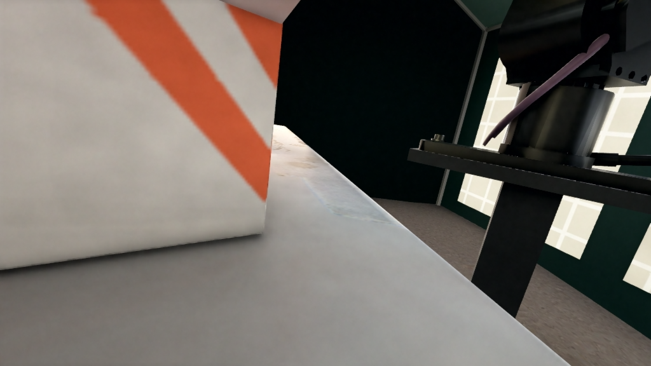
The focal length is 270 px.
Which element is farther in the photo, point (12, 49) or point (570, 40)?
point (570, 40)

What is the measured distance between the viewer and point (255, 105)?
57 millimetres

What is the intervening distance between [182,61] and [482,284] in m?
0.302

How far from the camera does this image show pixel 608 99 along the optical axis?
0.199m

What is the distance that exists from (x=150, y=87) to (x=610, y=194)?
0.899 ft

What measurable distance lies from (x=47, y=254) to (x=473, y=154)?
0.871ft

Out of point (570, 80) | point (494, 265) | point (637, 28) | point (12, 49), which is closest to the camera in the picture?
point (12, 49)

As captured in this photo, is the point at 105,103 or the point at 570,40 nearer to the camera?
the point at 105,103

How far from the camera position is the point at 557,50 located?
0.194 meters

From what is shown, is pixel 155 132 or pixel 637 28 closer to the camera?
pixel 155 132

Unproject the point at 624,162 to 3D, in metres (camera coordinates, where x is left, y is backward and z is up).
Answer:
(-0.229, -0.204, 0.016)

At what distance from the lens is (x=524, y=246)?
23.6cm

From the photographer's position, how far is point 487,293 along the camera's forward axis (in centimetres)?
25.7

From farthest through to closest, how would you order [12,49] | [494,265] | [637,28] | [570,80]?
[494,265]
[570,80]
[637,28]
[12,49]

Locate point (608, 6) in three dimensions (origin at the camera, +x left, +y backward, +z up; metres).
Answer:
(-0.181, -0.170, 0.113)

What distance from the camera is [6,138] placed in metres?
0.038

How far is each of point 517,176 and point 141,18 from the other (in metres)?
0.257

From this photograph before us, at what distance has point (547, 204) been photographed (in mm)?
223

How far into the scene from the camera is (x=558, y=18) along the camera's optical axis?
0.610 feet

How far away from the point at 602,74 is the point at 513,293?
0.619 feet

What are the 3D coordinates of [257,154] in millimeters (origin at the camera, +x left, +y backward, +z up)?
(15, -61, 7)

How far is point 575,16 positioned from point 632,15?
0.028 m

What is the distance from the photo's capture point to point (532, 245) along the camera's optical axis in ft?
0.763
